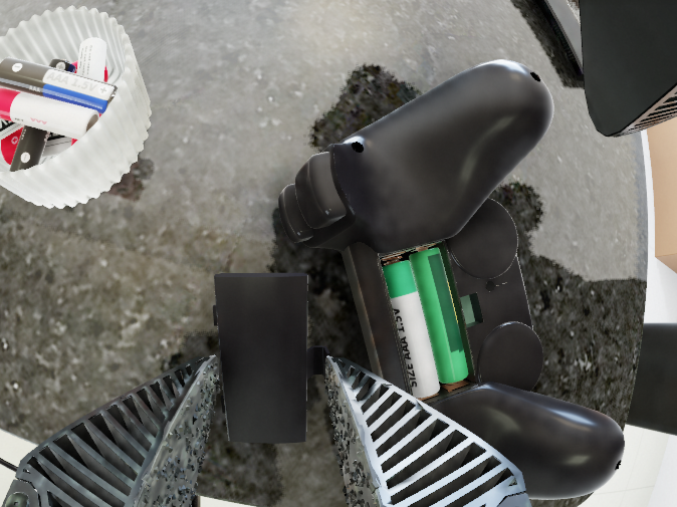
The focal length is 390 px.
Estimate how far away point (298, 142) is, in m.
0.147
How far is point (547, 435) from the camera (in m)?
0.100
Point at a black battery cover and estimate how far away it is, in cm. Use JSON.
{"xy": [259, 400], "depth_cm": 9.7}
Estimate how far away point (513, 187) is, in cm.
16.3
